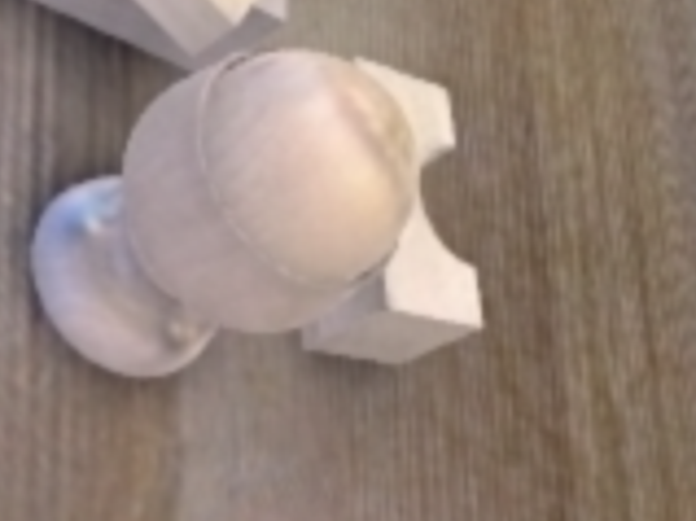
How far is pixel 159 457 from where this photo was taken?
0.942ft

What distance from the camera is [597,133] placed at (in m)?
0.439

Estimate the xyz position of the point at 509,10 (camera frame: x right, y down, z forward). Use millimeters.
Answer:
(49, -75, 431)

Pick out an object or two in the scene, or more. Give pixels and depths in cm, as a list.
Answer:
- wooden egg cup [190,269]: 24.8 cm

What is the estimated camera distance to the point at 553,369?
1.252 feet

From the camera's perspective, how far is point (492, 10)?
0.424 meters

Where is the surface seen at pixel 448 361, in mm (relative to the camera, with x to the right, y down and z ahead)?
(25, 25, 355)

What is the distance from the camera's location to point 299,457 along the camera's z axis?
12.24 inches

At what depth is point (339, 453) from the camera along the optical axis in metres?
0.319

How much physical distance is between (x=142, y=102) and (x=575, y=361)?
143 mm

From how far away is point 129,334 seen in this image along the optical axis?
0.917 ft

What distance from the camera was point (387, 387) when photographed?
0.337m
